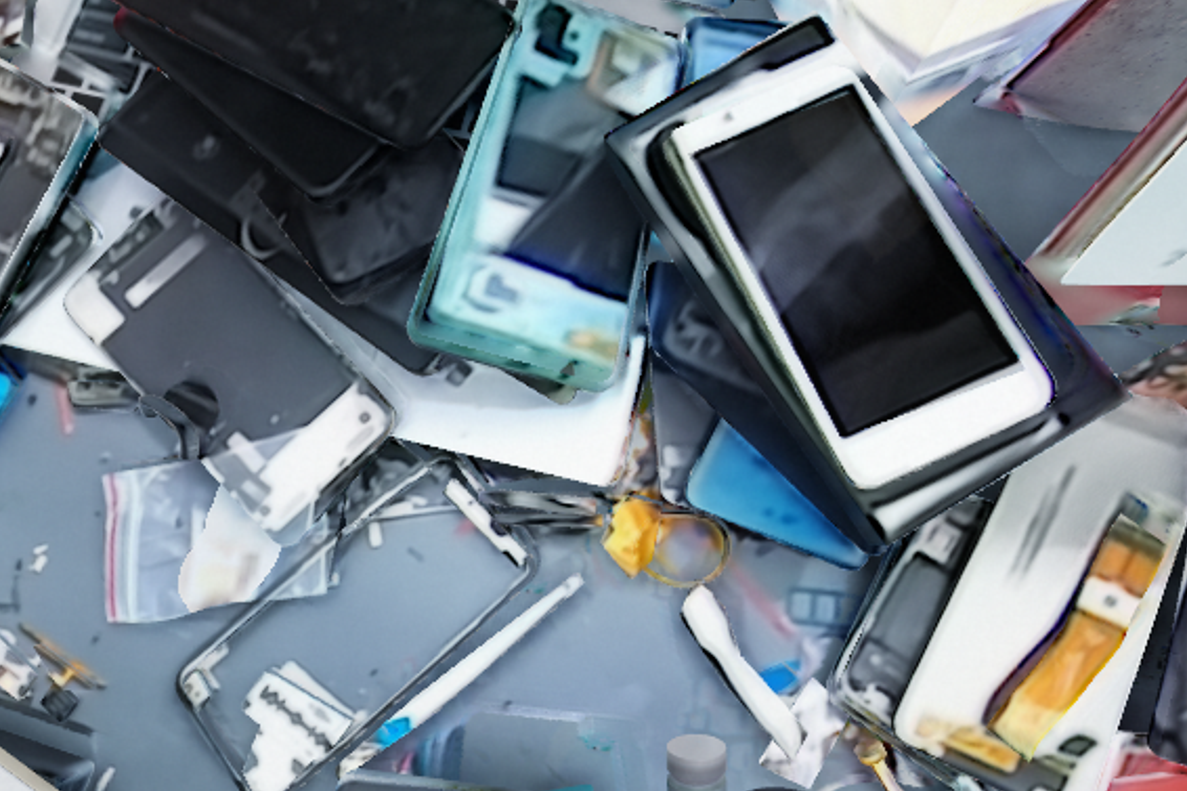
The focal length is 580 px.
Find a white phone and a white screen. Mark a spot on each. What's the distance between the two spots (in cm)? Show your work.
White phone: at (900, 290), depth: about 20.3 cm
White screen: at (1028, 622), depth: about 21.8 cm
Offset across the image: about 13.3 cm
Depth offset = 21.8 - 20.3 = 1.5 cm
Total distance = sqrt(offset across the image^2 + depth offset^2) = sqrt(13.3^2 + 1.5^2) = 13.4 cm
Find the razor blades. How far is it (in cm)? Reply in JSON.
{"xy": [284, 754], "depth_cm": 22.7}
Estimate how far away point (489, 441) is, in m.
0.24
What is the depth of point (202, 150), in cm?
24.4
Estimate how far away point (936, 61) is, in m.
0.23
